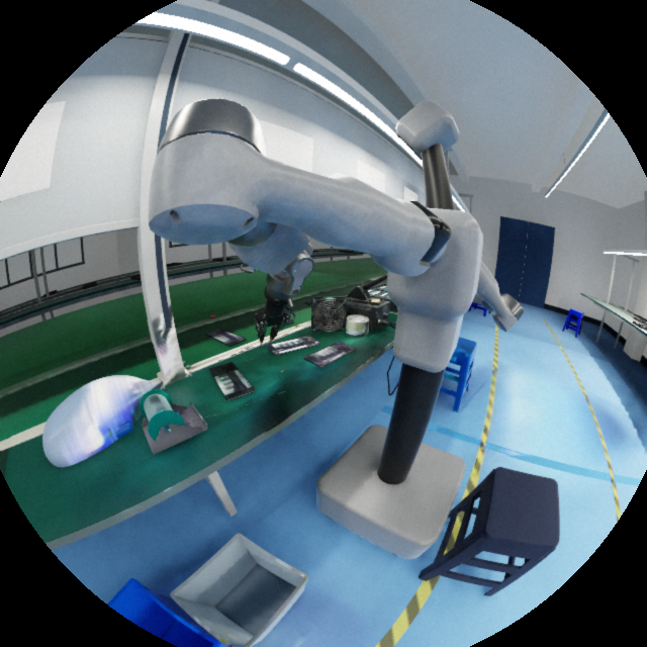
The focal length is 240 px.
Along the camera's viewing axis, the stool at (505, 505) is 17.2 inches out.
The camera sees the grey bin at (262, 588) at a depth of 19.7 inches.
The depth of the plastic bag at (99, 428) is 11.9 inches.
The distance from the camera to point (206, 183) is 4.8 inches.
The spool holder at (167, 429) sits 13.3 inches from the camera.
